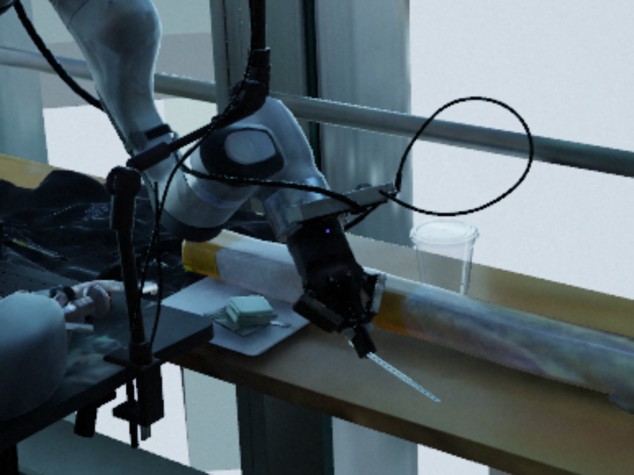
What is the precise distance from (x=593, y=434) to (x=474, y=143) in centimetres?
65.1

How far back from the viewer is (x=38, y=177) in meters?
2.69

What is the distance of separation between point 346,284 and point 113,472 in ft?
4.70

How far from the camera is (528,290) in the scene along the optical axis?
6.976 ft

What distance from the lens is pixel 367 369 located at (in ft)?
6.27

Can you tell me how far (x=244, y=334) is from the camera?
196.1 cm

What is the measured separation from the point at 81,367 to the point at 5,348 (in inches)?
6.94

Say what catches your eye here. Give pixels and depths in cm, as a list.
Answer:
- banknotes (230, 325): 197.8 cm
- small mint-green block (261, 308): 199.3 cm
- long wrapped roll (456, 320): 189.0 cm

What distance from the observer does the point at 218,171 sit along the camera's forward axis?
1.83 meters

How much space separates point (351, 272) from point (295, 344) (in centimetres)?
16.2

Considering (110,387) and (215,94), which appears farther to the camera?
(215,94)

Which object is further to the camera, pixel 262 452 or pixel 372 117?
pixel 262 452

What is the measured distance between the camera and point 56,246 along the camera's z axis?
2343 mm

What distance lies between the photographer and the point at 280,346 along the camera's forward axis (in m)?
1.99

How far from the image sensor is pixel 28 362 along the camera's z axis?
1.60 m

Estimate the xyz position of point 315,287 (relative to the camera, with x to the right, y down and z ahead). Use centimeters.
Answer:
(-0.2, 6.2, 186.0)

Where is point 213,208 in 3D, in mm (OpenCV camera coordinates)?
(-129, -36, 1876)

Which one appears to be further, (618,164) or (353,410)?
(618,164)
